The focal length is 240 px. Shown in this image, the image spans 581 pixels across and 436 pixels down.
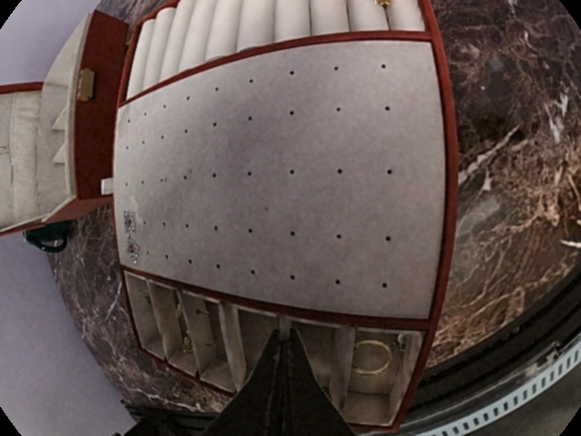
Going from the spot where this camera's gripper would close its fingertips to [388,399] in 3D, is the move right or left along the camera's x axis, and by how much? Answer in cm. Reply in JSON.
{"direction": "right", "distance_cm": 4.9}

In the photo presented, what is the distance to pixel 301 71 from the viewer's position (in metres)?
0.07

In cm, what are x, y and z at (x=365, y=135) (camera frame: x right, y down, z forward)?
(2.1, -2.3, 6.3)

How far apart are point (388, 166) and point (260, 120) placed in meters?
0.04

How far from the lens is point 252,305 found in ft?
0.26

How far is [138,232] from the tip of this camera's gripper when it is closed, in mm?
84

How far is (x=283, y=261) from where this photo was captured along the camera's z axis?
75mm

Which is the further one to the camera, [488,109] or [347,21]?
[488,109]

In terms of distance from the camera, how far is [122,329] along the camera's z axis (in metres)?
0.26

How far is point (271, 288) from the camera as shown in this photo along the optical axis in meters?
0.08

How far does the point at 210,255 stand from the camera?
8.5cm

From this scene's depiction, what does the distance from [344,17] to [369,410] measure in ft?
0.52

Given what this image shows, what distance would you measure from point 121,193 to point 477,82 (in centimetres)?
21.5

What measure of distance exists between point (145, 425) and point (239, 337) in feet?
1.42

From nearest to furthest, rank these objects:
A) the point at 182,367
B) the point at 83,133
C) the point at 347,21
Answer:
the point at 347,21
the point at 182,367
the point at 83,133

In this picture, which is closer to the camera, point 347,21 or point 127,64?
point 347,21

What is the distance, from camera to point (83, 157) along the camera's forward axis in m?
0.15

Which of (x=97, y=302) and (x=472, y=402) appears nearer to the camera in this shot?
(x=472, y=402)

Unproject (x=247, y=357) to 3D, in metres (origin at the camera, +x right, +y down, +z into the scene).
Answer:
(-0.023, 0.074, 0.111)

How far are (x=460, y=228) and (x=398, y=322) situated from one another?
9.0cm

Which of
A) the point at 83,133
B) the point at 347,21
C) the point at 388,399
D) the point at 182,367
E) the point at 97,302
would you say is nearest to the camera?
the point at 347,21

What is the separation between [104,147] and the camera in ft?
0.58

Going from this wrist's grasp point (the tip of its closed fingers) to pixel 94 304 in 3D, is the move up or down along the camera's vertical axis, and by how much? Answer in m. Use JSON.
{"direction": "down", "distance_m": 0.093}

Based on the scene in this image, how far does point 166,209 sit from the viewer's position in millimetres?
91

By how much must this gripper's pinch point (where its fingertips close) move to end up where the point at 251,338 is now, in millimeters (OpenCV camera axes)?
(-16, 8, 14)

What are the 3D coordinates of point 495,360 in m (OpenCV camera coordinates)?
(0.160, 0.111, 0.113)
